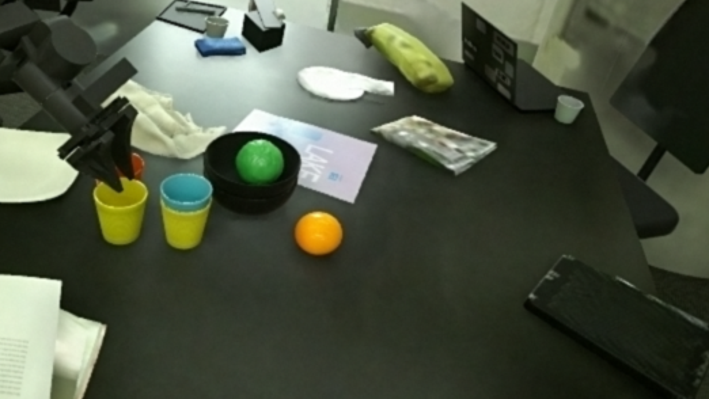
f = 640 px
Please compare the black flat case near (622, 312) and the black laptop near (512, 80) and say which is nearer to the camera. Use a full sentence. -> Between the black flat case near (622, 312) and the black laptop near (512, 80), the lens is nearest to the black flat case.
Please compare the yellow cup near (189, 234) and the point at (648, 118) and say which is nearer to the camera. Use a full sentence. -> Between the yellow cup near (189, 234) and the point at (648, 118), the lens is nearest to the yellow cup near (189, 234).
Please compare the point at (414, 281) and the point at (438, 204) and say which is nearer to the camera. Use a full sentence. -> Between the point at (414, 281) and the point at (438, 204), the lens is nearest to the point at (414, 281).
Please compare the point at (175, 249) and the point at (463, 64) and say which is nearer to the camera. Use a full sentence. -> Between the point at (175, 249) and the point at (463, 64), the lens is nearest to the point at (175, 249).
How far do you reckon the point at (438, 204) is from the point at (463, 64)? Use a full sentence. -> The vector from the point at (438, 204) to the point at (463, 64) has a length of 735 mm.
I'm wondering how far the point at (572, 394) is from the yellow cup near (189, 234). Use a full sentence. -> The segment joining the yellow cup near (189, 234) and the point at (572, 394) has a length of 615 mm.
